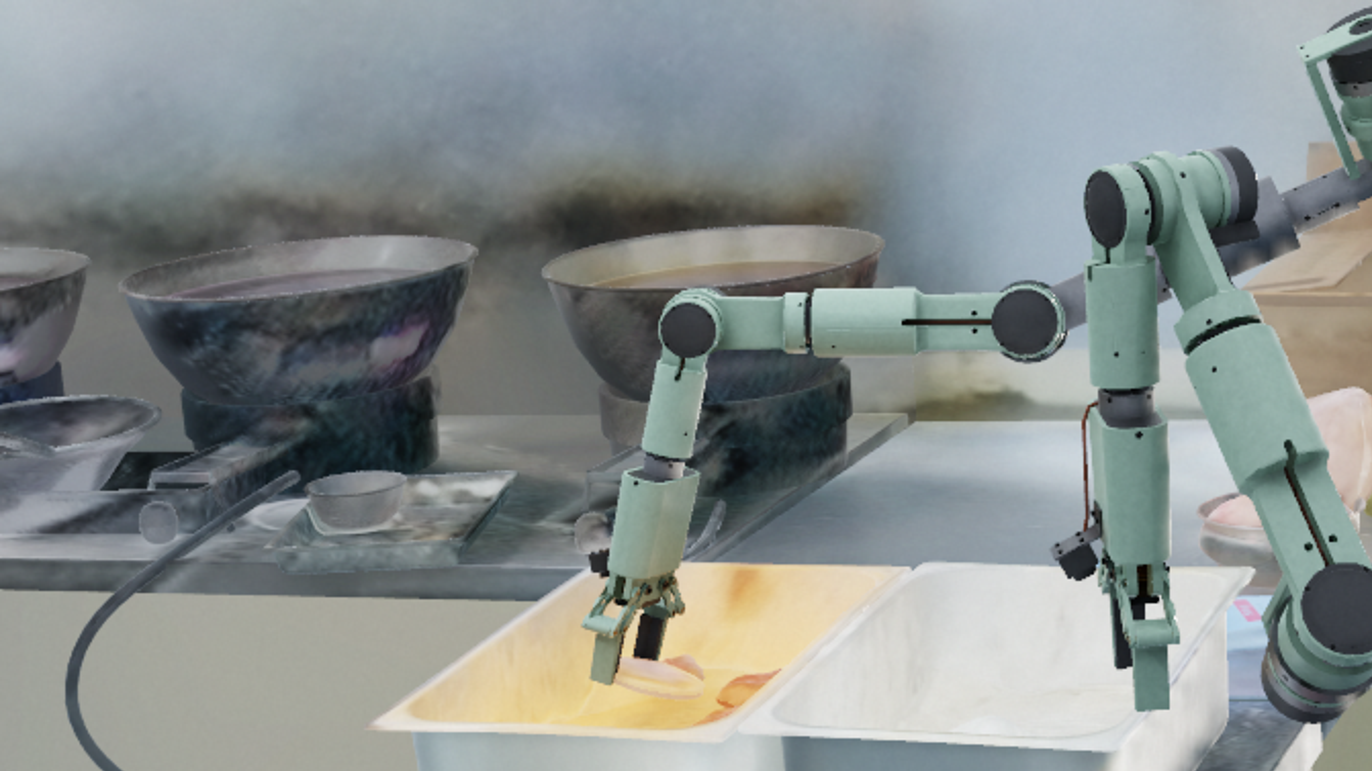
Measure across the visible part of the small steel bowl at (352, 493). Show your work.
Physical size ≈ 10.9 cm
Edge pixels: (312, 505), (402, 496)
Size in the image = √((402 - 312)² + (505 - 496)²) = 90 px
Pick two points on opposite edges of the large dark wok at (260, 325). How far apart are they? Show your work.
Physical size ≈ 40.8 cm
Edge pixels: (145, 337), (461, 305)
Size in the image = √((461 - 145)² + (337 - 305)²) = 318 px
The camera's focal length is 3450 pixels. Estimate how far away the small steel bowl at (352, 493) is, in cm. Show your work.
Depth = focal length · physical size / size in the image = 3450 · 10.9 / 90 = 417.8 cm
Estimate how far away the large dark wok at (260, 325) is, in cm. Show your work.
Depth = focal length · physical size / size in the image = 3450 · 40.8 / 318 = 442.6 cm
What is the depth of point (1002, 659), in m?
3.307
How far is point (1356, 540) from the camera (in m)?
2.168
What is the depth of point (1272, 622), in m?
2.208
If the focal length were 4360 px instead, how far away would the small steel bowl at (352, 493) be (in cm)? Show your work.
Depth = focal length · physical size / size in the image = 4360 · 10.9 / 90 = 528.0 cm
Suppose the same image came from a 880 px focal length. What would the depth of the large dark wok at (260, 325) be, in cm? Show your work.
Depth = focal length · physical size / size in the image = 880 · 40.8 / 318 = 112.9 cm
